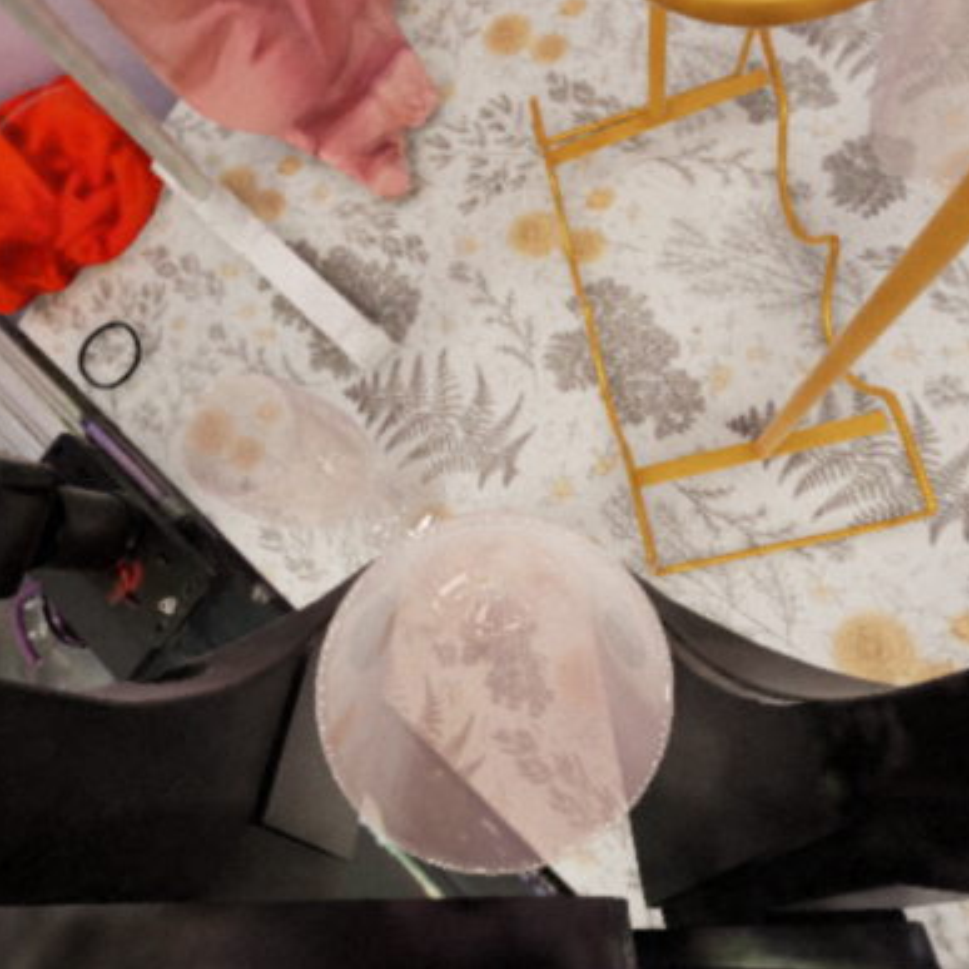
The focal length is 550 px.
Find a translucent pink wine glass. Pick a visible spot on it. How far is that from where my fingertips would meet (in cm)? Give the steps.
Where the fingertips would meet: at (492, 550), depth ~ 14.2 cm
Translucent pink wine glass: at (444, 732), depth ~ 12.6 cm
Ahead = object depth - fingertip depth = 12.6 - 14.2 = -1.6 cm
Right of the fingertips ~ -1.1 cm
Down from the fingertips ~ 4.1 cm
Distance = sqrt(ahead**2 + right**2 + down**2) = sqrt((-1.6)**2 + (-1.1)**2 + 4.1**2) = 4.5 cm
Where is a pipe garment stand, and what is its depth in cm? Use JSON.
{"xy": [78, 56], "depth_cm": 32.1}
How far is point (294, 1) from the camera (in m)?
0.37
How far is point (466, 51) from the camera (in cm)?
45.6
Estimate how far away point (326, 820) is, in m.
0.10
